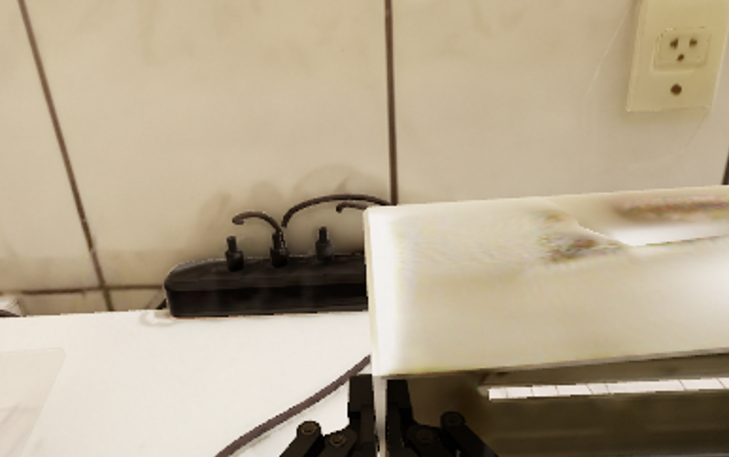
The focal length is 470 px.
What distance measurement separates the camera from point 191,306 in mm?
450

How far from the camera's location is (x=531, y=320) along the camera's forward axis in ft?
0.304

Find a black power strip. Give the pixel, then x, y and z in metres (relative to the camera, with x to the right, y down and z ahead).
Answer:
(244, 293), at (-0.115, 0.060, 0.445)

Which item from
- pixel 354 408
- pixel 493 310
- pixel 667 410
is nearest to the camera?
pixel 493 310

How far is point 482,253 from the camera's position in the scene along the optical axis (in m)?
0.107

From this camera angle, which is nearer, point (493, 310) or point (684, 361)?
point (493, 310)

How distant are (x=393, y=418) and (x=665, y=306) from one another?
0.084 metres

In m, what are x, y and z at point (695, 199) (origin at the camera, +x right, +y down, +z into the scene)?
(0.092, -0.009, 0.133)

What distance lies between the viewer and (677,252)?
0.096 metres

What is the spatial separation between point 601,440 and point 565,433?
1.6 centimetres

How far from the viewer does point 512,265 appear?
10.2cm

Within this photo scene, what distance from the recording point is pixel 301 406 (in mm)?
341

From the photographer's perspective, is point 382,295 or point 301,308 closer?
point 382,295

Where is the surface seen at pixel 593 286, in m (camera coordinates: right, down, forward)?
(0.045, 0.011, 0.095)

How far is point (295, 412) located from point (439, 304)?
0.896 ft

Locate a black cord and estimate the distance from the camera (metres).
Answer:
(263, 429), 0.323 metres

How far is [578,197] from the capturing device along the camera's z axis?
0.141 m

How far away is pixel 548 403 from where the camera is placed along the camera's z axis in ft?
0.774

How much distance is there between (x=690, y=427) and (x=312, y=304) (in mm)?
299
